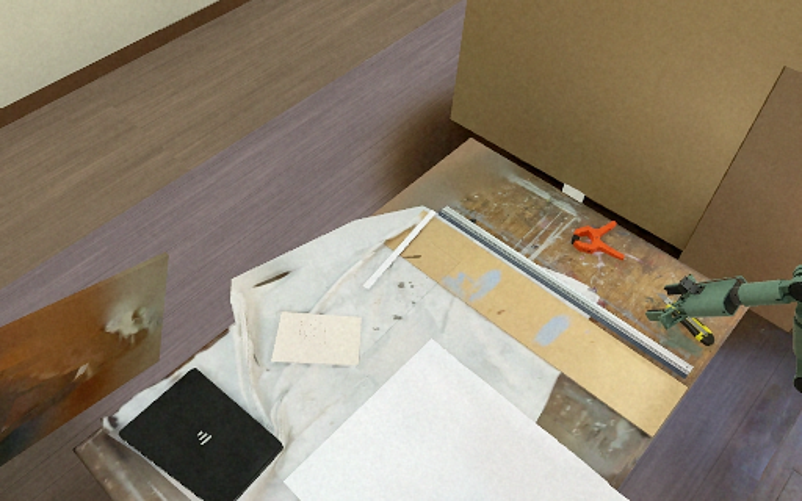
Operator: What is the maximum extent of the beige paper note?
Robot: 0.22 m.
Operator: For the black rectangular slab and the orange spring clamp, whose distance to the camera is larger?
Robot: The orange spring clamp.
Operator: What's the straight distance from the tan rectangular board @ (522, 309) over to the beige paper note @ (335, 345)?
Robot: 0.52 m.
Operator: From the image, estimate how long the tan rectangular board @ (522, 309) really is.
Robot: 0.84 m.
